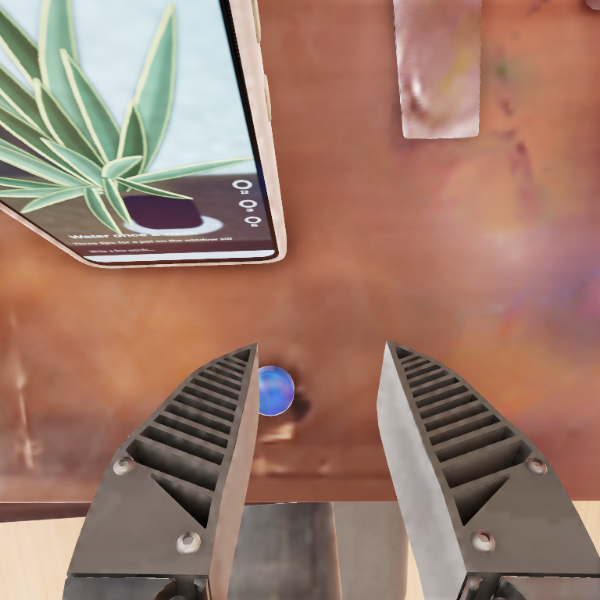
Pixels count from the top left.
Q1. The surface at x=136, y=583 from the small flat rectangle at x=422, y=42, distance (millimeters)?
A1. 181 mm or so.

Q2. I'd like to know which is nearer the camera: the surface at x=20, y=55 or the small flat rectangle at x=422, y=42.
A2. Should be the surface at x=20, y=55.

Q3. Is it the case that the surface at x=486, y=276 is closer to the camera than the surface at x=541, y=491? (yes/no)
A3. No

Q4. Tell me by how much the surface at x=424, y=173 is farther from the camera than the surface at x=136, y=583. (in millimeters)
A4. Looks like 110 mm.

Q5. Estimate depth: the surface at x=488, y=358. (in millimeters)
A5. I'd estimate 198 mm.

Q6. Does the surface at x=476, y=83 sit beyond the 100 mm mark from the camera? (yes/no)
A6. Yes

